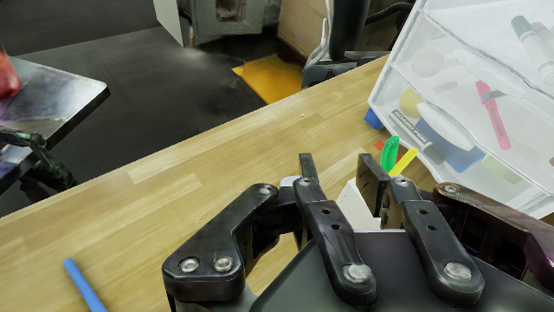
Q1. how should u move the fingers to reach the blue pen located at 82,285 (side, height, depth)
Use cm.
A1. left by 24.2; down by 16.8; forward by 5.8

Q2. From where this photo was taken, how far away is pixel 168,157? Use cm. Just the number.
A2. 42.2

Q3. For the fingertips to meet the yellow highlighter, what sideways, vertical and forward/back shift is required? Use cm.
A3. right by 9.7; down by 6.4; forward by 12.7

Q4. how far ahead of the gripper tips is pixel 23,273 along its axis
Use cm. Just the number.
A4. 7.0

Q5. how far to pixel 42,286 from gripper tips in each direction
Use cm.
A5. left by 28.8; down by 17.3; forward by 6.1

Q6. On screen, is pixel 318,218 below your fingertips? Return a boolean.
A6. True

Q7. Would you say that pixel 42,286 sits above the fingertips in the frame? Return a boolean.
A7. False

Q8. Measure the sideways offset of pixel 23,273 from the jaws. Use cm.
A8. left by 31.3

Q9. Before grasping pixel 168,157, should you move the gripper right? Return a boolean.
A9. False

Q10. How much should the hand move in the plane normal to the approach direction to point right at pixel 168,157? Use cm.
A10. left by 20.3; down by 9.5

